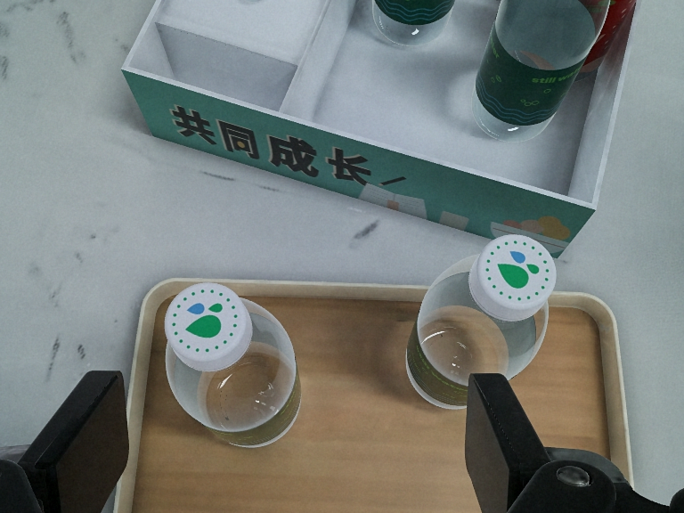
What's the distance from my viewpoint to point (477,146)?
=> about 51.7 cm
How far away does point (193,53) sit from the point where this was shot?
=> about 48.0 cm
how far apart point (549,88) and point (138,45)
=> about 25.6 cm
